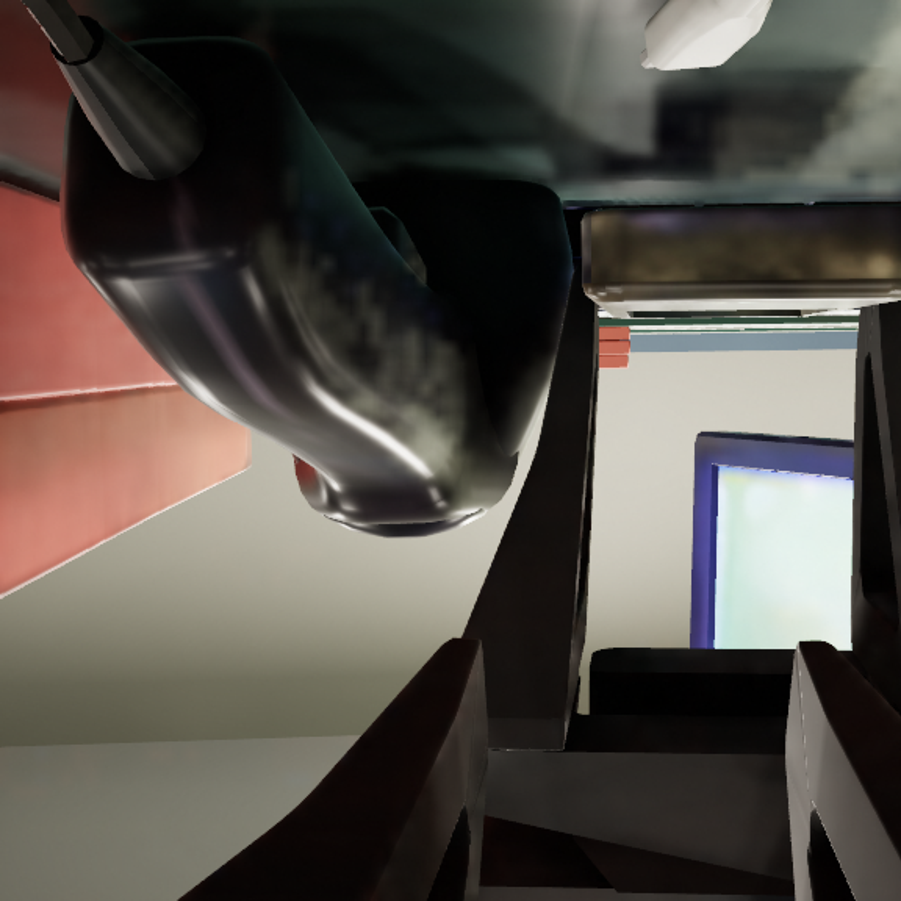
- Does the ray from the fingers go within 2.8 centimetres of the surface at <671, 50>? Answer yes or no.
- no
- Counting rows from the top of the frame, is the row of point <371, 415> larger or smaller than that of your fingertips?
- The row number is smaller for point <371, 415>.
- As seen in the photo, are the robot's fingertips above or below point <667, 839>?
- The robot's fingertips appear above point <667, 839> in the photo.
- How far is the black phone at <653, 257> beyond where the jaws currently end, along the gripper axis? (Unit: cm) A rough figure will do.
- 7 centimetres ahead.
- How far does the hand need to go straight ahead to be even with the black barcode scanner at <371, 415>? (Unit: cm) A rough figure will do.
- Approx. 8 centimetres.
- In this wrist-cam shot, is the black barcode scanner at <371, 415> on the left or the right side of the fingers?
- From what I can see, left.
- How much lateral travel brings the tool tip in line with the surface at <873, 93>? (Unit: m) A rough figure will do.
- Looks like 0.03 metres to the right.
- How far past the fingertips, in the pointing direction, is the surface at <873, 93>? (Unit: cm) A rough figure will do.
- Roughly 10 centimetres.
